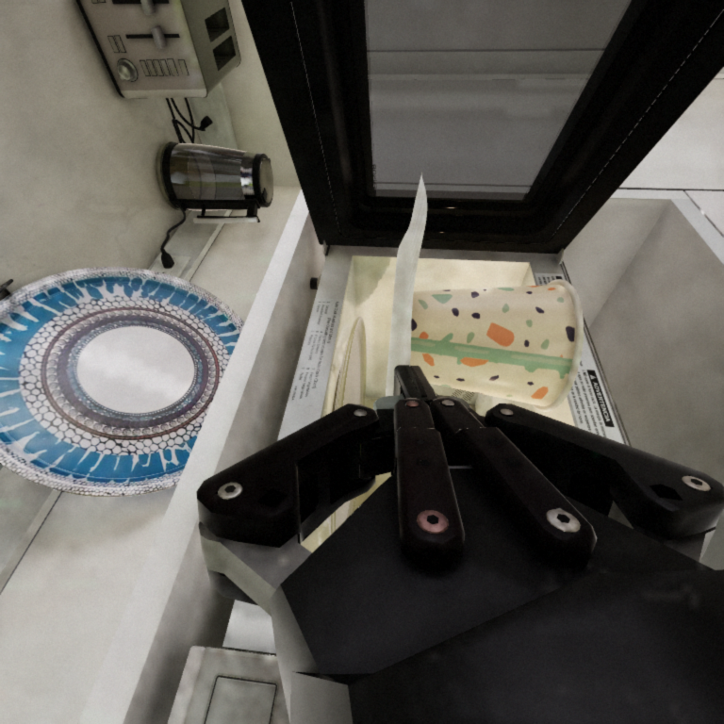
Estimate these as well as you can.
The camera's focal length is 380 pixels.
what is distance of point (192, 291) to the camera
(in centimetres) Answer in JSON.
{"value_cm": 76.3}

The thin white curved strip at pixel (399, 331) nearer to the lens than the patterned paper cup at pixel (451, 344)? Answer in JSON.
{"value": true}

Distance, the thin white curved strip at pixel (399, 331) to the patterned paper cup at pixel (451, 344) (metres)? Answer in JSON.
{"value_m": 0.053}

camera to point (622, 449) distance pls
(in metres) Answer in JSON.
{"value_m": 0.103}

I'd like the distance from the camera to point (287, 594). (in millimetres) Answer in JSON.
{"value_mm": 63}

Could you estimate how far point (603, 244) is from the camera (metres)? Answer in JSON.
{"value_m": 0.446}

